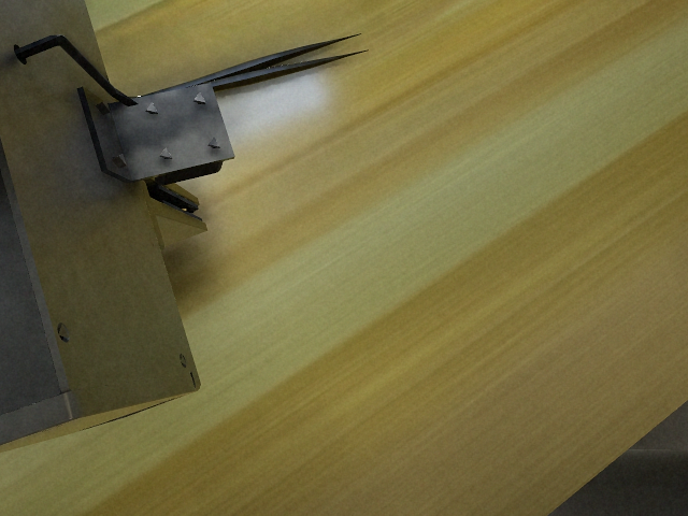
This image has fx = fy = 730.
Operator: Relative to the camera, is the point at x=69, y=185 farther off than the black tweezers at x=251, y=76?
[A] No [B] Yes
Robot: A
Operator: Let me know the depth of the point at x=338, y=400.
[A] 0.765 metres [B] 0.178 metres [C] 0.370 metres
Robot: C
Operator: What's the camera's distance to the point at x=25, y=449?
[A] 0.334 metres [B] 0.212 metres
Robot: A
Operator: Say which is nearer to the lens: the point at x=548, y=63 or the point at x=45, y=146.
[A] the point at x=45, y=146 [B] the point at x=548, y=63
Robot: A
Operator: Depth of the point at x=605, y=445 from the viewer?
[A] 1.235 metres [B] 0.697 metres [C] 0.393 metres
Robot: C
Operator: Range to the point at x=644, y=189?
[A] 0.274 metres [B] 0.437 metres
Robot: B
Operator: Compute the norm of the vector from the black tweezers at x=251, y=76 to the point at x=338, y=400.
[A] 0.375 metres [B] 0.178 metres [C] 1.674 metres [D] 0.792 metres
Robot: B
